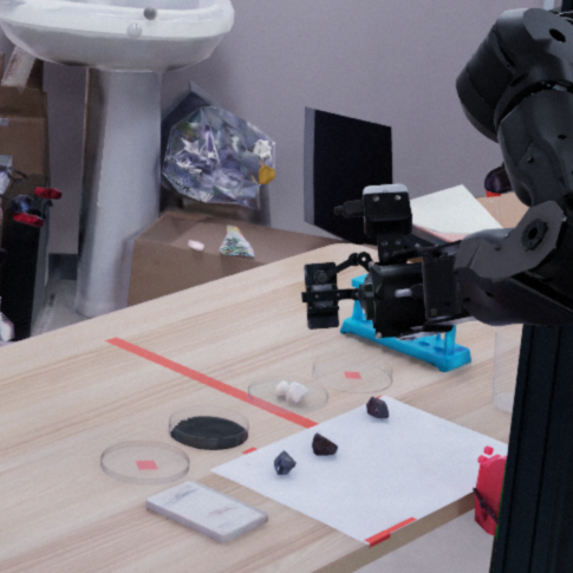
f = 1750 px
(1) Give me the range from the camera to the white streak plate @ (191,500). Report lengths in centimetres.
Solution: 172
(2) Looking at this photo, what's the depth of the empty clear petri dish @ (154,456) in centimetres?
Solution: 182
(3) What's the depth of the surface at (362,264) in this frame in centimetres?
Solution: 161
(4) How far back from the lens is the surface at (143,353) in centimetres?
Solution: 209
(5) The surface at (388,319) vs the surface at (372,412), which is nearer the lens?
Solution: surface at (388,319)
